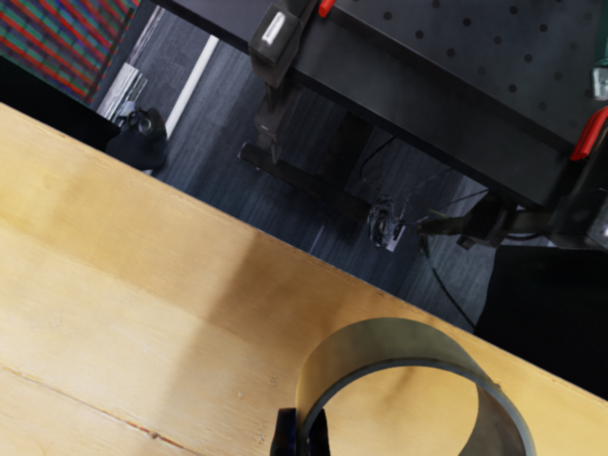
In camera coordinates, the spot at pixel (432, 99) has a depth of 8.5 in.
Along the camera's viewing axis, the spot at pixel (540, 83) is 8.2 in out.
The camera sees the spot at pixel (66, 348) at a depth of 7.1 in.
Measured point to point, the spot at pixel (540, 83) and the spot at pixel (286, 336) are 9.8 in apart.
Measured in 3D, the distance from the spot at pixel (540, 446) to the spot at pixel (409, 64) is 11.0 in.
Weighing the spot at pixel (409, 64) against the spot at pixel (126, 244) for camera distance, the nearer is the spot at pixel (126, 244).
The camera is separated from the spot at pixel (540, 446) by 7.8 in.
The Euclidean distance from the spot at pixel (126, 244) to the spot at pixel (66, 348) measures 2.9 in.
